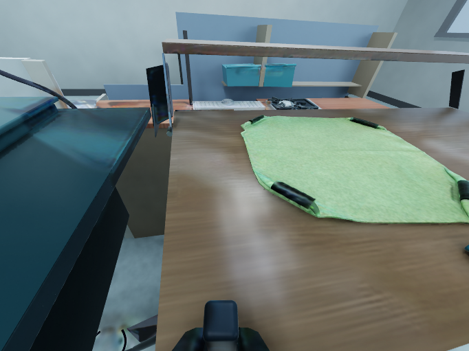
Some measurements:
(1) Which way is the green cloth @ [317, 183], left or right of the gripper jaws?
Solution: right
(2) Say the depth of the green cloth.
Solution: ~9.2 inches
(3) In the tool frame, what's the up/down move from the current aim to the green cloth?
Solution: 4.1 inches up
